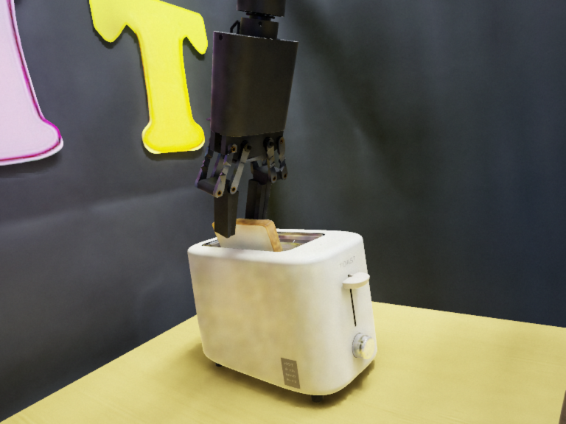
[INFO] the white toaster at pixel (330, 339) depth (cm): 43.9
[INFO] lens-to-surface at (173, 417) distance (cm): 48.1
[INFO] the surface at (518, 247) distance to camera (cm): 99.2
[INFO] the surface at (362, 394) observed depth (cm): 46.3
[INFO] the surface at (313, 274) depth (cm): 42.7
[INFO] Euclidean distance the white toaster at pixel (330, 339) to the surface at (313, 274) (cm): 7.5
